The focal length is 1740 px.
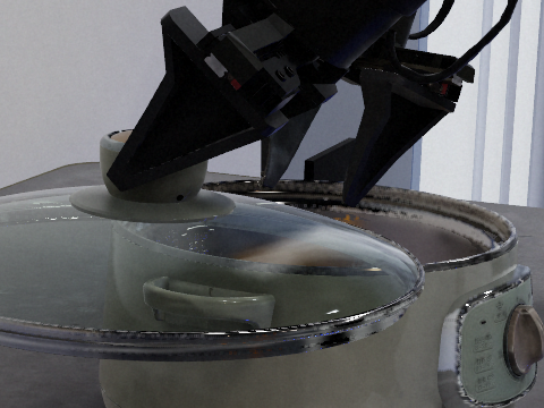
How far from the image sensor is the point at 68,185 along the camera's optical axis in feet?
5.806

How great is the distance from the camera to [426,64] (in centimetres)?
98.6

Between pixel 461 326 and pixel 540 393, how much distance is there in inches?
9.62

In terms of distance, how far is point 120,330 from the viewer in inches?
24.58

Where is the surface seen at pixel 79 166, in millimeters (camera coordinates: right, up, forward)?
(-206, 41, 1872)

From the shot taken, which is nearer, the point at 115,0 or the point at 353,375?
the point at 353,375

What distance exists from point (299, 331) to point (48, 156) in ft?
4.068

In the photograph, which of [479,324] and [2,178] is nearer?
[479,324]

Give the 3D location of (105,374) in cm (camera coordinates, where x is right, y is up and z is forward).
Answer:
(-9.6, -9.8, 100.3)

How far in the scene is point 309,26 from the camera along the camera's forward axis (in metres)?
0.674

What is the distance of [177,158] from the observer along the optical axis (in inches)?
27.28

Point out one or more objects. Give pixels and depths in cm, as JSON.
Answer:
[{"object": "clear lid", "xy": [91, 273], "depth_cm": 65.6}]

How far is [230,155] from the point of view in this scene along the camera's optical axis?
2376mm

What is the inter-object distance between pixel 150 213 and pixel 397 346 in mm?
258

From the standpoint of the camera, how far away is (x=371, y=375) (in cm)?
92.2

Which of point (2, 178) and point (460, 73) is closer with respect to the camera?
point (460, 73)

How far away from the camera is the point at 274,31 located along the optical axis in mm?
669

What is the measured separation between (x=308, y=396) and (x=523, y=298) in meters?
0.145
